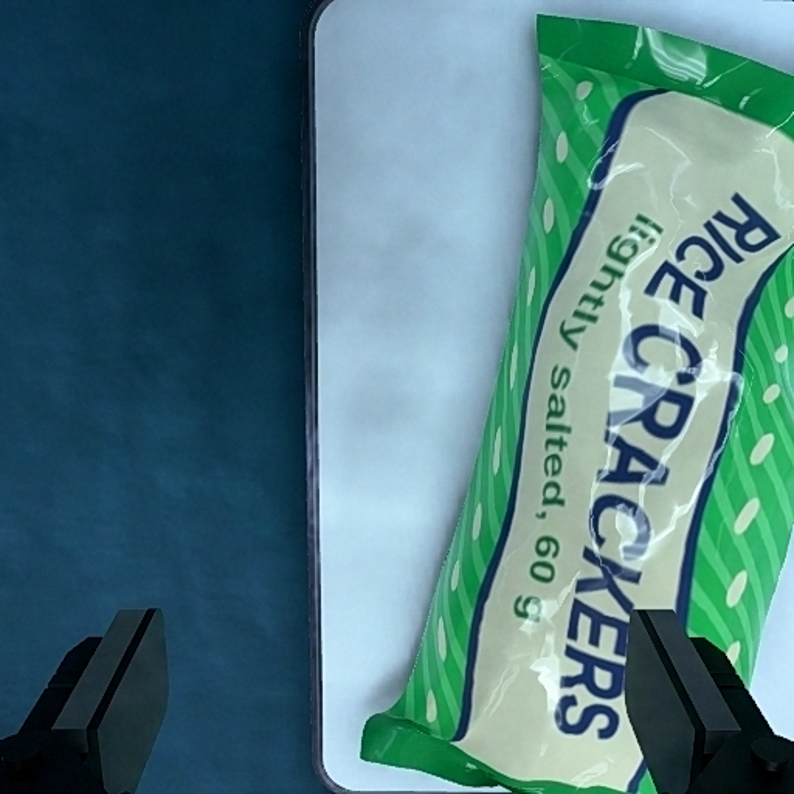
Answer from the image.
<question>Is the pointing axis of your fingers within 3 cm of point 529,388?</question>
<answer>no</answer>
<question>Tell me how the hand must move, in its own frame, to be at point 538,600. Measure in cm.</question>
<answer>Move 3.3 cm right, 1.2 cm down and 3.5 cm forward.</answer>
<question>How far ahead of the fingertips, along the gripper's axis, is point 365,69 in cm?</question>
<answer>Still 7.0 cm.</answer>
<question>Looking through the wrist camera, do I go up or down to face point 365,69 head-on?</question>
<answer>Nudge it up.</answer>
